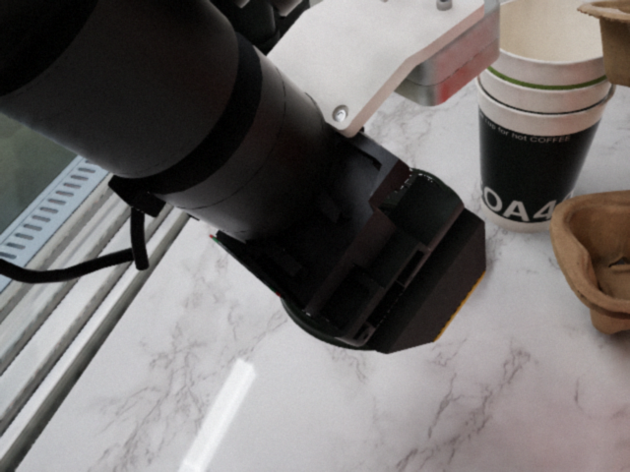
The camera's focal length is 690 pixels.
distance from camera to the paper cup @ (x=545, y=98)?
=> 412 mm
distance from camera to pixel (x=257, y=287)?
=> 485 mm
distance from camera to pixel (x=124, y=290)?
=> 495 mm
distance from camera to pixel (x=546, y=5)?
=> 456 mm
